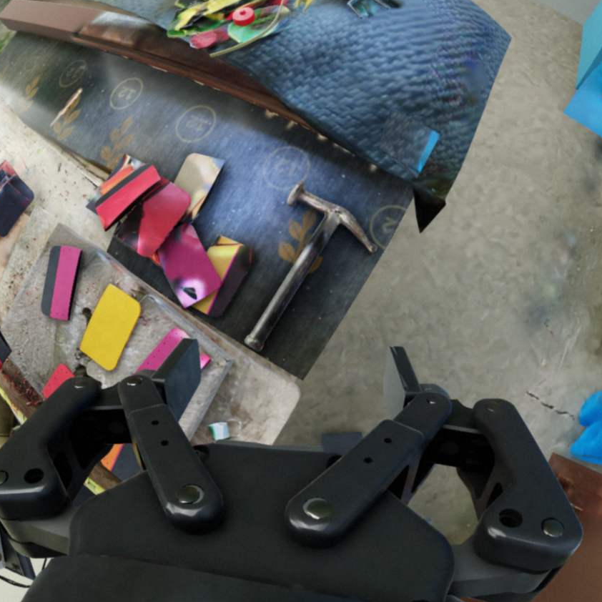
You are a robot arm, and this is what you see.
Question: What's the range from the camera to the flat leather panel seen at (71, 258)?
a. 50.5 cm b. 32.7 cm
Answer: a

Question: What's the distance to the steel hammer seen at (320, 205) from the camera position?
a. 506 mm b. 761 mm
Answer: a

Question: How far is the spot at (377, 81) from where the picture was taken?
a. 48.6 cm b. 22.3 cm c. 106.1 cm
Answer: a

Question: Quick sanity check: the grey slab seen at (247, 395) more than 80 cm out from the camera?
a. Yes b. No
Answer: b

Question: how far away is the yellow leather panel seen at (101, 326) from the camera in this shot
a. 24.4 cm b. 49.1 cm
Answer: b

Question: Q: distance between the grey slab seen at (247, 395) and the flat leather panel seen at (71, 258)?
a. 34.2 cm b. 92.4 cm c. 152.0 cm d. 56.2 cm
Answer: a

